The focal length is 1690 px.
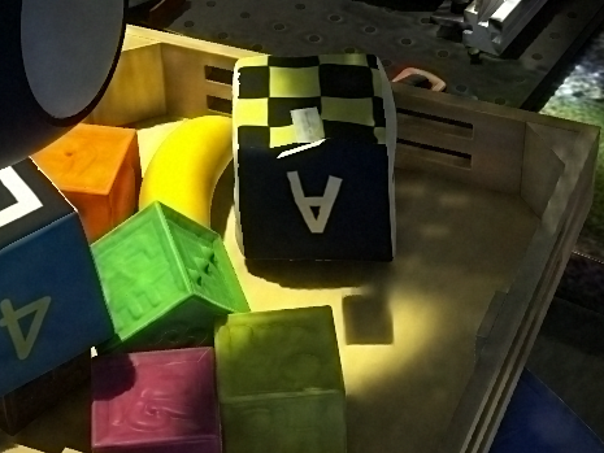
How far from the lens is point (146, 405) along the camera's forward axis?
71.1 cm

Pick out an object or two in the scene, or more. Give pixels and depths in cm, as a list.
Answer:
- lime block (282, 416): 72.3 cm

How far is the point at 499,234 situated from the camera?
2.839ft

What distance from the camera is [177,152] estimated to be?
0.856 meters

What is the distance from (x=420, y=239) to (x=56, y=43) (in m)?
0.424

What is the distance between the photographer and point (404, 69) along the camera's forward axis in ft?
3.356

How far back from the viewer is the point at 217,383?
71.9 cm

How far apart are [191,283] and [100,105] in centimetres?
22.0

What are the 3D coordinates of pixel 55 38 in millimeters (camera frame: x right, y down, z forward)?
(-68, -52, 462)

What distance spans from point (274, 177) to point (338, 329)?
80 mm

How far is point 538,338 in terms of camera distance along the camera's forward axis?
90.73 inches

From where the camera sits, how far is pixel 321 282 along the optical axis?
0.841 m

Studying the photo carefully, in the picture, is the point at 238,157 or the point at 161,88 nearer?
the point at 238,157

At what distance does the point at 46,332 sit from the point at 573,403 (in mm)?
1586

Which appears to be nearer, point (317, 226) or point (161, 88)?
point (317, 226)

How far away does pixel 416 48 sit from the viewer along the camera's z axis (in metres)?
1.038

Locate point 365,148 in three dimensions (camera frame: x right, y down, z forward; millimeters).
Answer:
(30, -37, 795)

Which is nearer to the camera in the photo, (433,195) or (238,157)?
(238,157)
